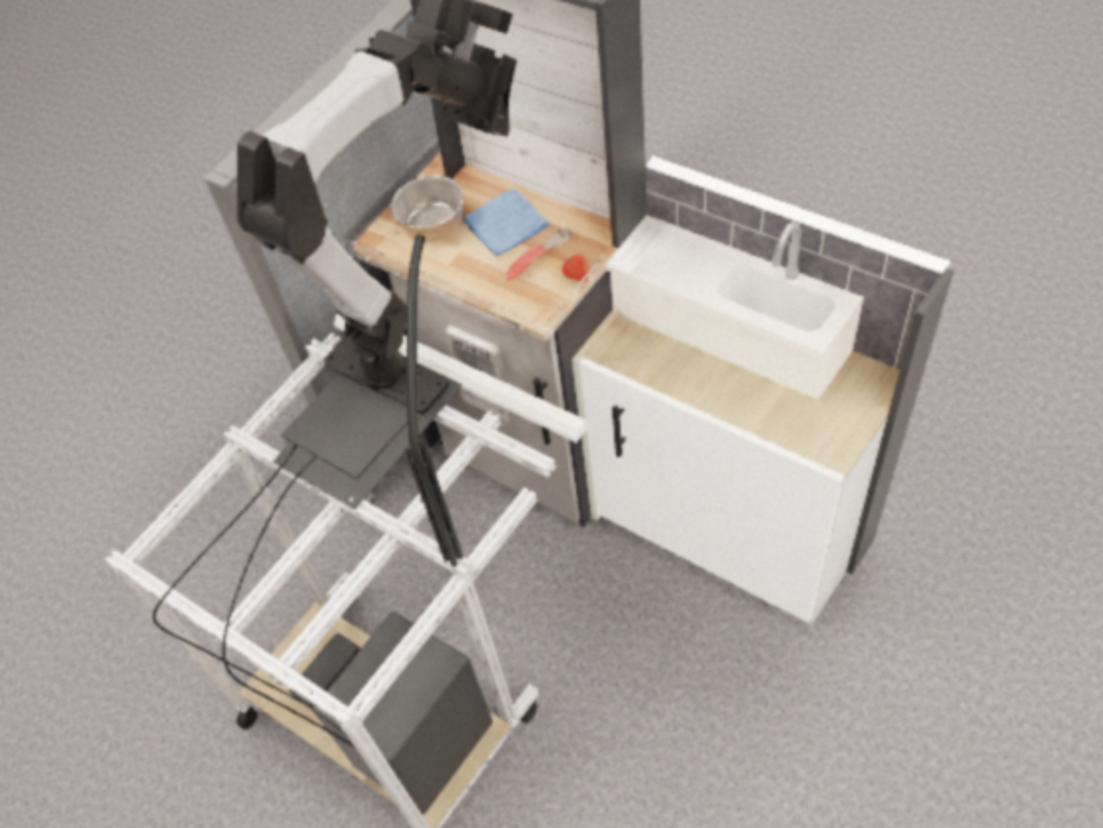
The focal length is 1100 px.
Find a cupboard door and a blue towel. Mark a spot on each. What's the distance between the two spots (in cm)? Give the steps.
Cupboard door: at (774, 493), depth ~ 173.1 cm
Blue towel: at (491, 218), depth ~ 180.0 cm
Gap across the image ~ 63.6 cm
Depth gap = 180.0 - 173.1 = 6.9 cm
Total distance = sqrt(gap across the image**2 + depth gap**2) = sqrt(63.6**2 + 6.9**2) = 64.0 cm
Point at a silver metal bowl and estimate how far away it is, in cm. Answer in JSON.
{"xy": [443, 212], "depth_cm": 183.3}
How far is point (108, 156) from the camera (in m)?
3.010
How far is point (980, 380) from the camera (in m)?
2.226
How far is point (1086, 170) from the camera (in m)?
2.458
